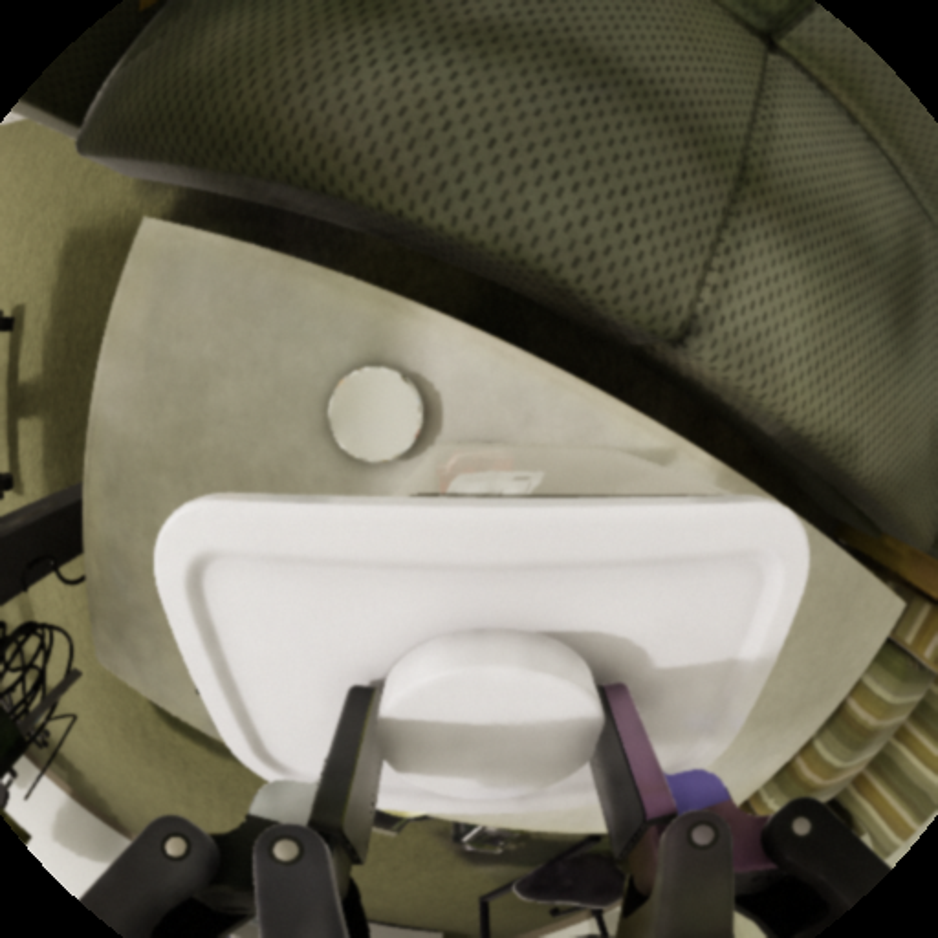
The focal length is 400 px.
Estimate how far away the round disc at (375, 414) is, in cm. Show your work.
Physical size ≈ 6.3 cm
Endpoints: (375, 366), (375, 461)
Size in pixels = 461 - 366 = 95 px
Depth = focal length * physical size / size in pixels = 400 * 6.3 / 95 = 26.5 cm
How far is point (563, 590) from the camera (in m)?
0.075
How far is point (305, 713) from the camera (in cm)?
8.5
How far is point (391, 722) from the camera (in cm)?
7.0
